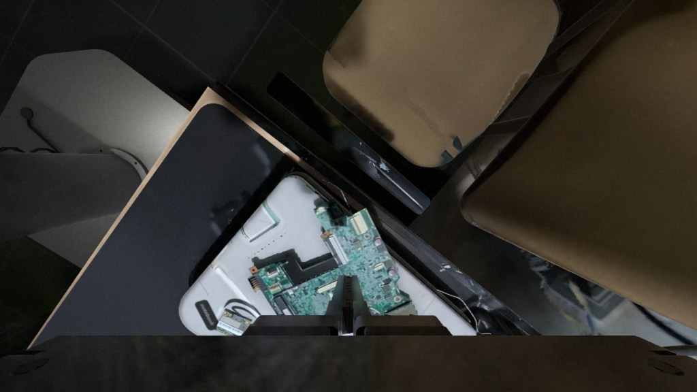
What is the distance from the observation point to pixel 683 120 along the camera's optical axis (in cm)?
21.8

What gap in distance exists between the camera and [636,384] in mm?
39

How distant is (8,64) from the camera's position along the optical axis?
870 millimetres

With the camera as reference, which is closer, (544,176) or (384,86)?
(544,176)

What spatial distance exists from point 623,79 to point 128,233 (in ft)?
2.065

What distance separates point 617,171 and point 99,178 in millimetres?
887

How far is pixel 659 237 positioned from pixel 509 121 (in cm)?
34.8

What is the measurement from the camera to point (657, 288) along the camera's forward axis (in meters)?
0.180

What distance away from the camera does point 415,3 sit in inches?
18.41

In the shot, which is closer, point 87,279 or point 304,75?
point 87,279

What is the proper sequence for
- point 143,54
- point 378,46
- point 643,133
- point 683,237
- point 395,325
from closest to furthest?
1. point 395,325
2. point 683,237
3. point 643,133
4. point 378,46
5. point 143,54

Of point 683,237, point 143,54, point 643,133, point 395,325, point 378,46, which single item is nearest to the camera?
point 395,325

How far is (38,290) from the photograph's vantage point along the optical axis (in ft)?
3.395

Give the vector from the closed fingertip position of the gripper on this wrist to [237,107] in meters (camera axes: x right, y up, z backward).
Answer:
(-0.113, 0.149, -0.080)

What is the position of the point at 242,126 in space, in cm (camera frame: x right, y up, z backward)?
(-10.9, 7.2, -22.4)

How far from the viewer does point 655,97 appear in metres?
0.245

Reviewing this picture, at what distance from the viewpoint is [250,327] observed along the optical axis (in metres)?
0.061

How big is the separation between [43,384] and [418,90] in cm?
57.9

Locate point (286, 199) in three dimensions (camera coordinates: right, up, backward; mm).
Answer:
(-56, -3, -193)

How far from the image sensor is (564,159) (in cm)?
28.1

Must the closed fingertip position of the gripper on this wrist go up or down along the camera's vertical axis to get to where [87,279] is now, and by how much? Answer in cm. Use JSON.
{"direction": "down", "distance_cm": 3.7}

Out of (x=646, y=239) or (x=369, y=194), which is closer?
(x=646, y=239)

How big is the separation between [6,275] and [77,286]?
1533mm

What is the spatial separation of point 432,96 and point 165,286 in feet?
1.916

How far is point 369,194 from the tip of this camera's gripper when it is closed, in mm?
869

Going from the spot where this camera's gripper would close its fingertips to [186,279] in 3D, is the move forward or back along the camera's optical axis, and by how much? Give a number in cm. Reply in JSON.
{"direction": "forward", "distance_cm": 10.9}

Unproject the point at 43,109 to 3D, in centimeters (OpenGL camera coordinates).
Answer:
(-78.8, 22.4, -56.0)
